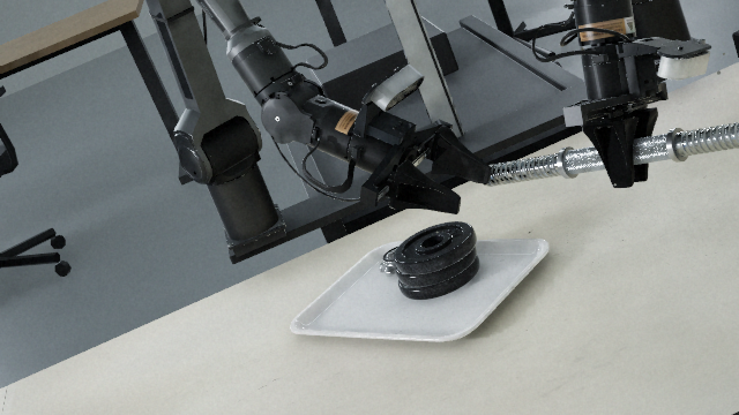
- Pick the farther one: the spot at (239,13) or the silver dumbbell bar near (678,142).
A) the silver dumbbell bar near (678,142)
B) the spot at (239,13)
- B) the spot at (239,13)
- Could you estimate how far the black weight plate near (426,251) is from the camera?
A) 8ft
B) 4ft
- B) 4ft
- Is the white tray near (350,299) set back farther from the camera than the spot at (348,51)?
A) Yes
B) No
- B) No
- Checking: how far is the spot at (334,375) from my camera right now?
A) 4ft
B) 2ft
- A) 4ft
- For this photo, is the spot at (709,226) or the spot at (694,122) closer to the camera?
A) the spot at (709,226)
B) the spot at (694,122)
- A) the spot at (709,226)
